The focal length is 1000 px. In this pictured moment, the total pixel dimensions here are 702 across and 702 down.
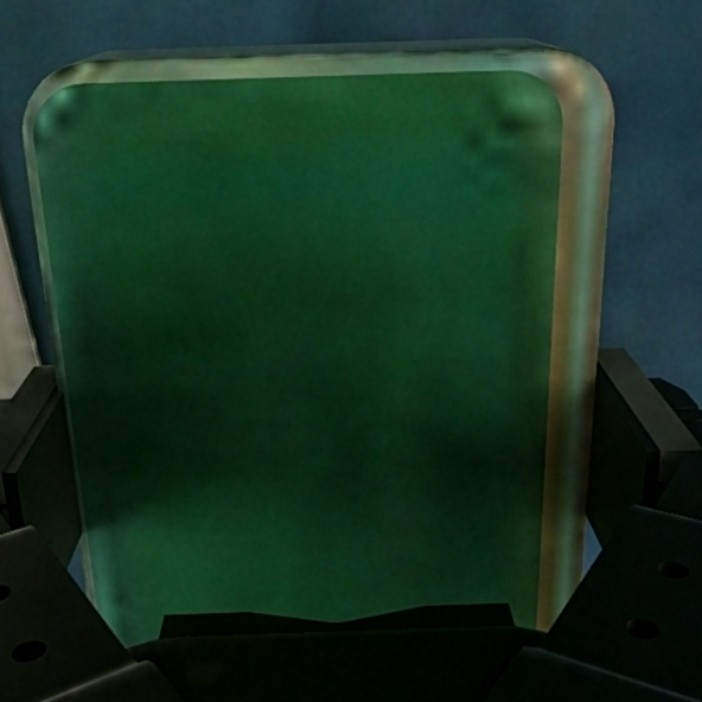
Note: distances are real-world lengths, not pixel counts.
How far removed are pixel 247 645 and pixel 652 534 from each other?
0.036 meters

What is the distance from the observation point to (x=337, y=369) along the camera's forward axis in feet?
0.444

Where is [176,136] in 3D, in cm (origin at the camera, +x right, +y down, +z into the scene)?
(-2.2, -2.7, 12.4)

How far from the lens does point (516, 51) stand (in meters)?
0.121

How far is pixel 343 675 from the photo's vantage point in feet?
0.263

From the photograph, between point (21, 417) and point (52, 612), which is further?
point (21, 417)

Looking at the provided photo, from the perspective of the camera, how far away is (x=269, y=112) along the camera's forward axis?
123 millimetres

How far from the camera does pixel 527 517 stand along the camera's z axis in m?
0.144

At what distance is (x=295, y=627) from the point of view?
0.088m

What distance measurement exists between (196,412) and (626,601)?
0.241ft

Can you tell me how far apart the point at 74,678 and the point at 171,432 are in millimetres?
68

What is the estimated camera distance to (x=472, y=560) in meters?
0.147

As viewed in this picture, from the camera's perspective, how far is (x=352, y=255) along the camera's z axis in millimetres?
130

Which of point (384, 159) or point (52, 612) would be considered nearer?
point (52, 612)

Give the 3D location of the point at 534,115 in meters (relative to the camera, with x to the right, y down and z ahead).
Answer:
(0.023, -0.029, 0.124)

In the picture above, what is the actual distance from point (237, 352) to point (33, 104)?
0.040m

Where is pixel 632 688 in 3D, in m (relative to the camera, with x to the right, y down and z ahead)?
(0.018, 0.022, 0.066)

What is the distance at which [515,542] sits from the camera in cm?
14.6

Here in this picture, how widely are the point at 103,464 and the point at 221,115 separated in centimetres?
5.1

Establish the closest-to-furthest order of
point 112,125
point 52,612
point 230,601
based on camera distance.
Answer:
point 52,612
point 112,125
point 230,601

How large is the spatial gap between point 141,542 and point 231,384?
28 mm

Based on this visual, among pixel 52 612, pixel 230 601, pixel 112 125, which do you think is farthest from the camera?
pixel 230 601

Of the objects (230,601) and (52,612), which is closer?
(52,612)
